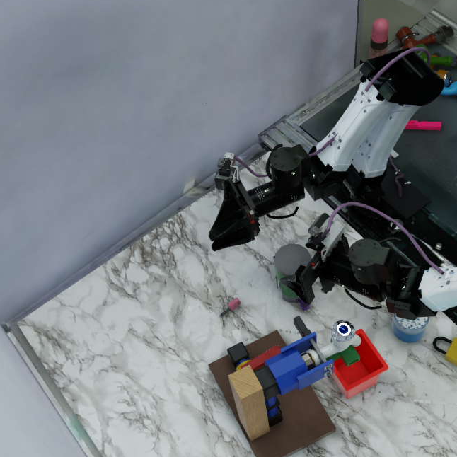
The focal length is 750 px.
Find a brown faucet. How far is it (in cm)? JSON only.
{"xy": [407, 33], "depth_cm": 187.1}
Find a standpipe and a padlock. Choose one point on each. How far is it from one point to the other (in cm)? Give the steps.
Standpipe: pixel (276, 429), depth ≈ 139.2 cm
Padlock: pixel (455, 350), depth ≈ 142.3 cm
Gap in the image plane ≈ 37.3 cm
Depth gap = 142.3 − 139.2 = 3.1 cm
Distance = √(gap in the image plane² + depth gap²) = √(37.3² + 3.1²) = 37.4 cm
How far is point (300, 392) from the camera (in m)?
1.424
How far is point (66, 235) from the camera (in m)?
1.572
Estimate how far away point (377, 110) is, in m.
1.352
